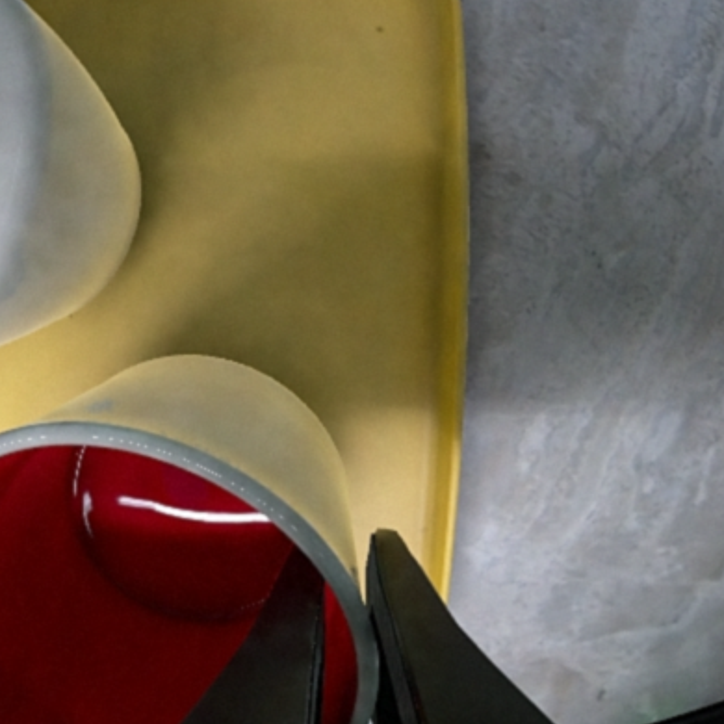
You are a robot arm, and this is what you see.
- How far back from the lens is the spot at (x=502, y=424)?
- 7 inches
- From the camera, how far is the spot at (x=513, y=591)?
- 8 inches
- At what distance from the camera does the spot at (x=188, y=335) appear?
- 7 inches
